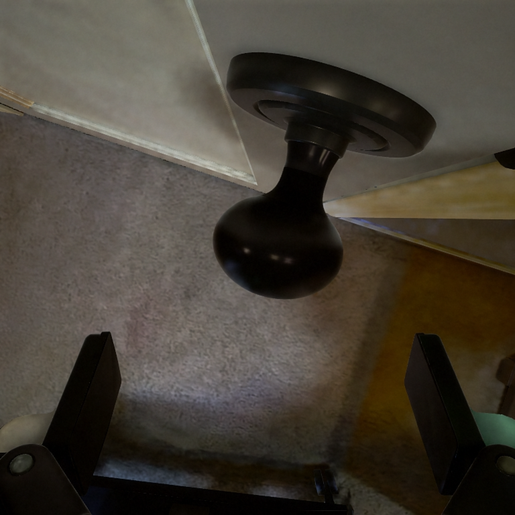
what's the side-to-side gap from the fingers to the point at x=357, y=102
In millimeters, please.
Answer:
Looks like 25 mm right.
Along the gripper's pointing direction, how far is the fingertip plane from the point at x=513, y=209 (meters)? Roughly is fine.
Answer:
0.11 m more.
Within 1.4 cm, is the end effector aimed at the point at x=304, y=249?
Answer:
No.
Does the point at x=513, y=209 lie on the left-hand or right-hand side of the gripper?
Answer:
Going by the photo, right.
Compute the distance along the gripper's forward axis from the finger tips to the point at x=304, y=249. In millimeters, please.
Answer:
8 mm or so.
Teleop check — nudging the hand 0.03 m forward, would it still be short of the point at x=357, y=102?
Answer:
No.
